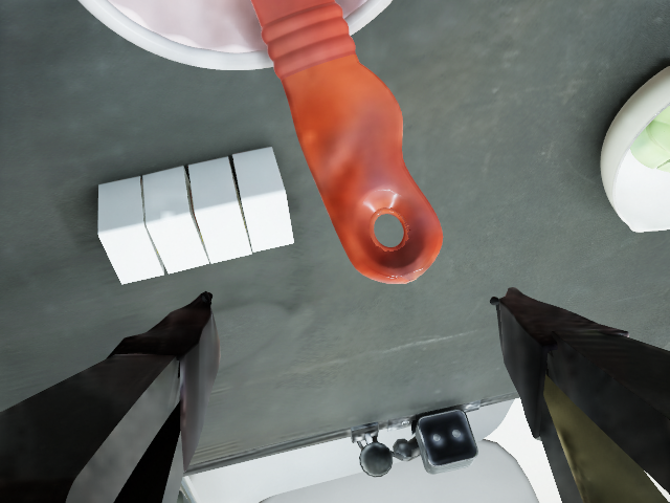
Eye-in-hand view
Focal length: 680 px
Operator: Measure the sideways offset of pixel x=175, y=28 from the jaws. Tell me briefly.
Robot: Maybe 4.4 centimeters to the left.
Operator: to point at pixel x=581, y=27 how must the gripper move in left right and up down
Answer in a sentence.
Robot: Correction is 12.8 centimeters to the right and 1.0 centimeters up.
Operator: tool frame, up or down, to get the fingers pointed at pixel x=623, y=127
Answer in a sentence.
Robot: For pointing at pixel x=623, y=127, the required vertical shift in the end effector's frame is down.
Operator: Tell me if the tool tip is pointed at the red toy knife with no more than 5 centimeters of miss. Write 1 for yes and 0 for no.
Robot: 1
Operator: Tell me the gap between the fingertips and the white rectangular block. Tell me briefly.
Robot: Approximately 18.4 centimeters.
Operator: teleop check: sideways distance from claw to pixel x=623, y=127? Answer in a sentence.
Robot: It's 15.9 centimeters to the right.
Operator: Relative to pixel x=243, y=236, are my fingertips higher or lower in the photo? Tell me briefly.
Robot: In the photo, the fingertips appear lower than pixel x=243, y=236.
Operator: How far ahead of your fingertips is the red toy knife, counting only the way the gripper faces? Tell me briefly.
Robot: 4.6 centimeters along the approach axis.
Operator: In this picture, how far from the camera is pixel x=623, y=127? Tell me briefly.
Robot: Roughly 36.6 centimeters from the viewpoint.
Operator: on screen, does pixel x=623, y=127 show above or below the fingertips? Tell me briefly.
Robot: Pixel x=623, y=127 appears above the fingertips in the shot.
